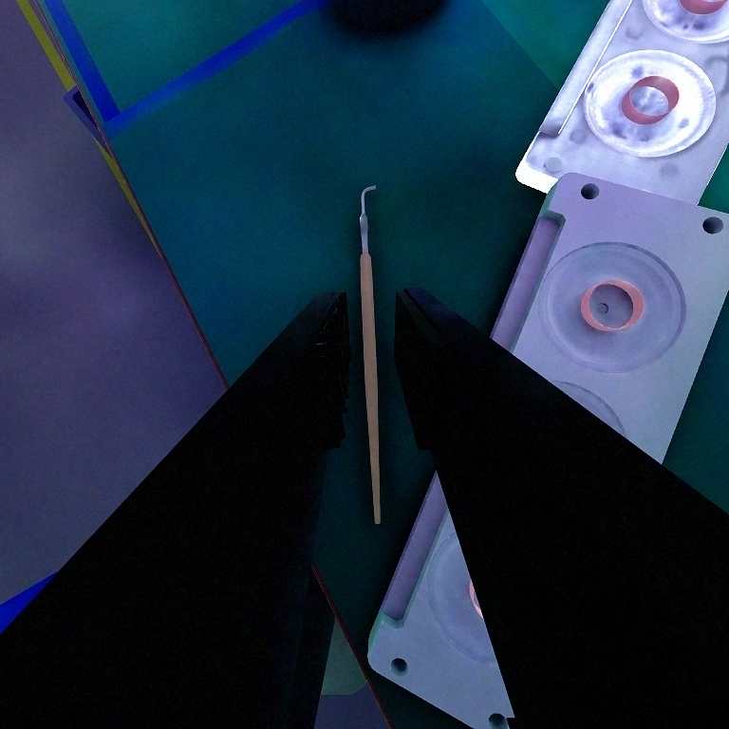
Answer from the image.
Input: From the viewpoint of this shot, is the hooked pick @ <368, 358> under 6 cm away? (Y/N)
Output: N
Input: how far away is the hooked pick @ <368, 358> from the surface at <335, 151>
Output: about 11.8 cm
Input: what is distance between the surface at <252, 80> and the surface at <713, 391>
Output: about 28.7 cm
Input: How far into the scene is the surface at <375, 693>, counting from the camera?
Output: about 9.2 cm
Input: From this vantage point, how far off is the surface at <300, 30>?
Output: about 12.6 cm
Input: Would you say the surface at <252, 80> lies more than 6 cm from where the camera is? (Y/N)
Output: Y
